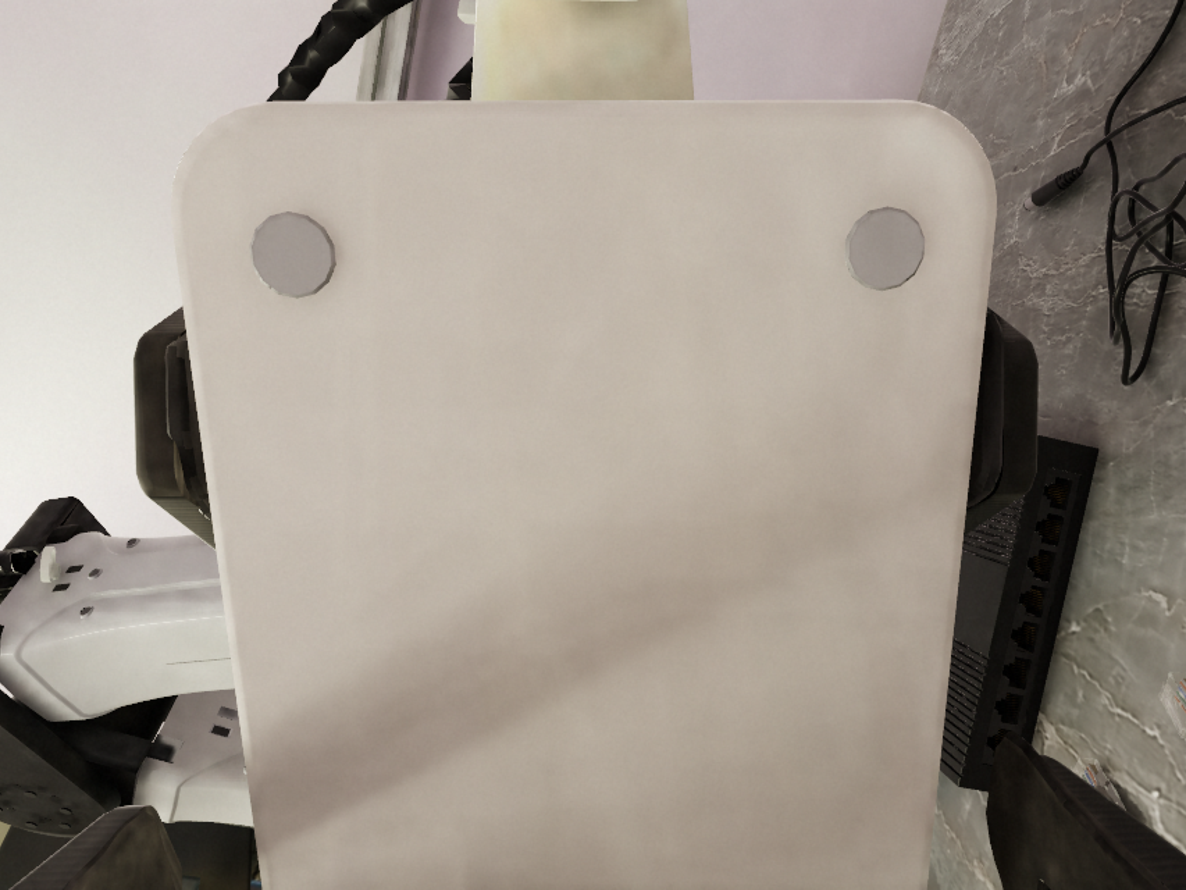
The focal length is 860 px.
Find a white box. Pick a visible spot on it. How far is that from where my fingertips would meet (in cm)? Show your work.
Where the fingertips would meet: at (588, 826), depth ≈ 9.5 cm
White box: at (467, 650), depth ≈ 8.0 cm
Forward = object depth − fingertip depth = 8.0 − 9.5 = -1.5 cm
Right of the fingertips ≈ -1.1 cm
Down from the fingertips ≈ -2.3 cm
Straight-line distance = √(forward² + right² + down²) = √((-1.5)² + (-1.1)² + (-2.3)²) = 3.0 cm
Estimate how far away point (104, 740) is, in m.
0.364
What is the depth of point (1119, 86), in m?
0.370
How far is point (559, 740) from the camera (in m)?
0.083
